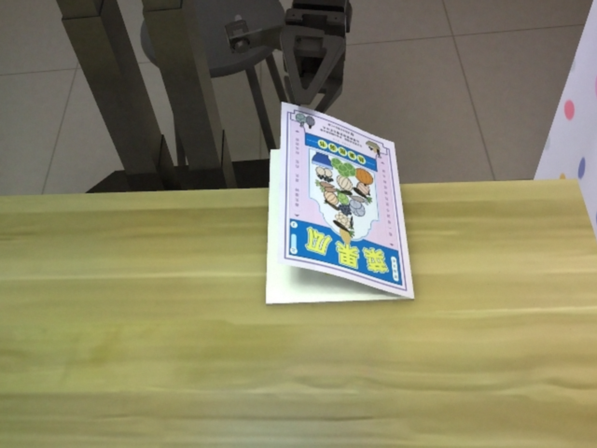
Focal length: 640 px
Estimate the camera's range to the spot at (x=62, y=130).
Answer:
189 centimetres
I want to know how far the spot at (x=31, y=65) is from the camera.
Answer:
209 centimetres
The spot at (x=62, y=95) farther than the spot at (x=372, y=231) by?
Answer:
135 centimetres
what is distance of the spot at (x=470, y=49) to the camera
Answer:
197 centimetres
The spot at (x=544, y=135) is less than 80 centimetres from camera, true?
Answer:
no
